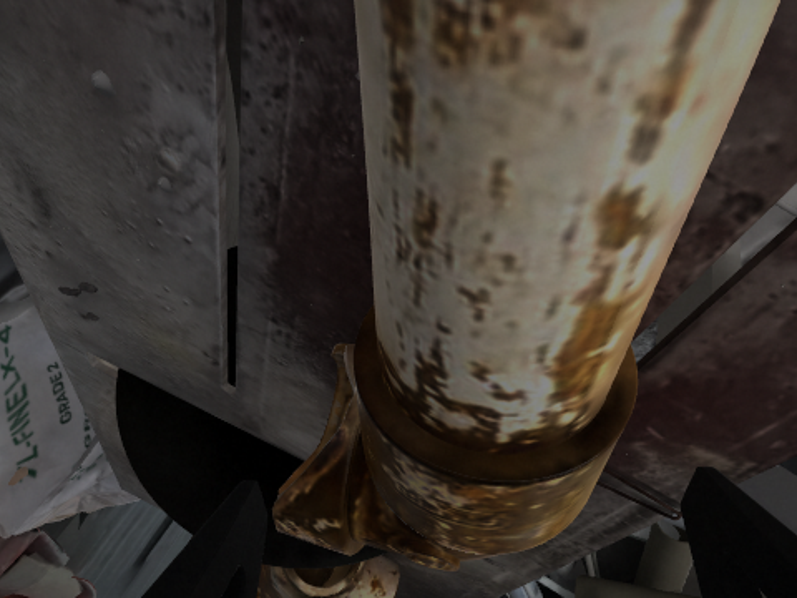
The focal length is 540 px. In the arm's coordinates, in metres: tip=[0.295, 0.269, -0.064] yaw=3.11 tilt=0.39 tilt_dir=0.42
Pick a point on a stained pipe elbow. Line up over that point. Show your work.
Stained pipe elbow: at (460, 426)
Where the gripper would land: (507, 390)
Gap right in the image ≈ -0.010 m
Gap up in the image ≈ -0.019 m
Image right, in the arm's axes = (cos(yaw), sin(yaw)) = (cos(3.11), sin(3.11)) = (-1.000, 0.032)
Image up, in the arm's axes = (-sin(yaw), cos(yaw)) = (-0.032, -1.000)
Move = gap right × image right + gap up × image up = -0.010 × (-1.000, 0.032) + (-0.019) × (-0.032, -1.000) = (0.011, 0.019) m
Goal = tip + move = (0.295, 0.269) + (0.011, 0.019) = (0.306, 0.288) m
Distance to move = √(0.011² + 0.019²) = 0.022 m
Lined up before the move (within 0.02 m)? 0.022 ≥ 0.02, so no
